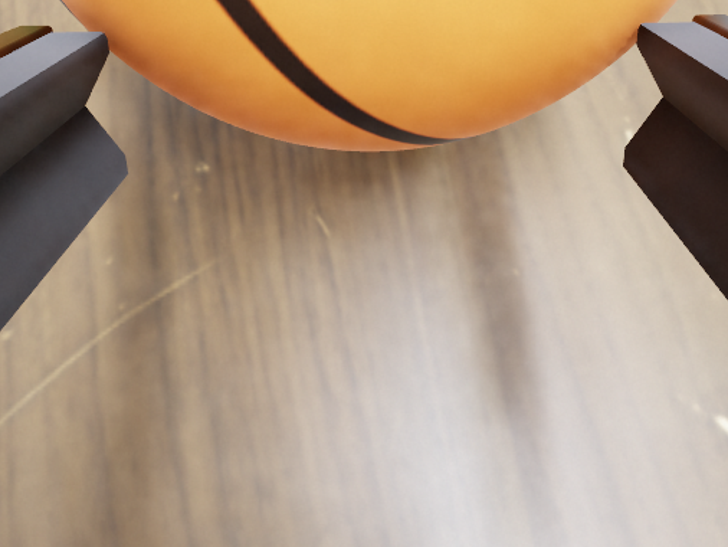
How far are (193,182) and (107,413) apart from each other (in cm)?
6.3

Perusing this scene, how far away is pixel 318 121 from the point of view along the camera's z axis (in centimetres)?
11.4

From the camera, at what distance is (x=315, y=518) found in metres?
0.199

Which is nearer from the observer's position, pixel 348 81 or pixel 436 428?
pixel 348 81

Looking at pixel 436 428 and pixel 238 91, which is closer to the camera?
pixel 238 91

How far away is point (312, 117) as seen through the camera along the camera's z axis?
0.113 meters

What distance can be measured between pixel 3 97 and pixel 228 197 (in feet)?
0.464

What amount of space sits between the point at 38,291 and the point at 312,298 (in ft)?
0.229

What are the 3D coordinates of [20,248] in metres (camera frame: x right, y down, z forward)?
(-0.036, -0.003, 0.090)

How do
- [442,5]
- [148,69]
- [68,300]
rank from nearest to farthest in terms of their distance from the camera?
[442,5], [148,69], [68,300]

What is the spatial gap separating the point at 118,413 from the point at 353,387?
0.187ft

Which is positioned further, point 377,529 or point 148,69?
point 377,529

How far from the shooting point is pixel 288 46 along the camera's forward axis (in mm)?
99

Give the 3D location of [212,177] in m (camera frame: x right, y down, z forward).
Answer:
(-0.040, -0.025, 0.228)

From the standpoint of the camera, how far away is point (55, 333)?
0.216 metres

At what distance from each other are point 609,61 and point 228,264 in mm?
125

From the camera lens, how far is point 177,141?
9.12 inches

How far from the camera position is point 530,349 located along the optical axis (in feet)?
0.689

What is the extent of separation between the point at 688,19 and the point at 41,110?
0.199 m

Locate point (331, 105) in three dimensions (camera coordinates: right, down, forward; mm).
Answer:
(-4, -21, 109)

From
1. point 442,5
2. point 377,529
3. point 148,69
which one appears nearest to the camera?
point 442,5

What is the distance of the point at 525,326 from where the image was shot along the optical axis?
0.695 feet

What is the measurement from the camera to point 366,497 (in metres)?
0.200
